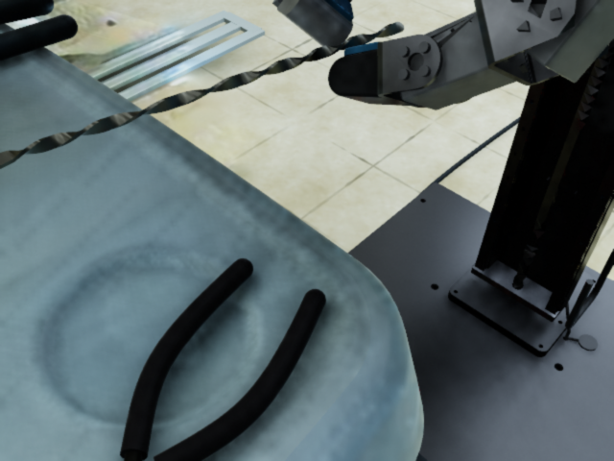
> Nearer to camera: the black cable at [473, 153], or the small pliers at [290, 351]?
The small pliers
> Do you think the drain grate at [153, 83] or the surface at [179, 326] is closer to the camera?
The surface at [179, 326]
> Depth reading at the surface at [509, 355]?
38.4 in
